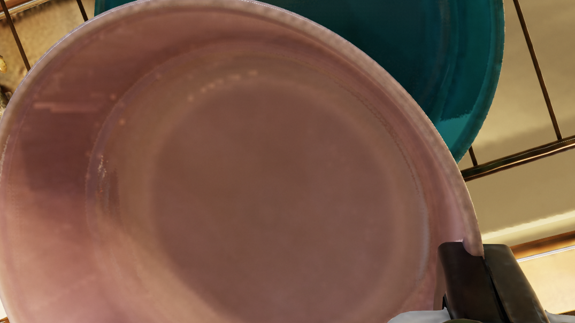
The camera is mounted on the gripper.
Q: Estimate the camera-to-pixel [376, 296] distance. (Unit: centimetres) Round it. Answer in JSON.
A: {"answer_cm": 20}
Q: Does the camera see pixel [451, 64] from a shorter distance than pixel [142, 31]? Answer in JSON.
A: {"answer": false}
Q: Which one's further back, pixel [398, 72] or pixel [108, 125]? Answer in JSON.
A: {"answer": "pixel [398, 72]"}
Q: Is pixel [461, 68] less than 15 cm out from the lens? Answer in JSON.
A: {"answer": false}
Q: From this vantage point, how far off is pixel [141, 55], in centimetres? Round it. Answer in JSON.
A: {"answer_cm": 19}
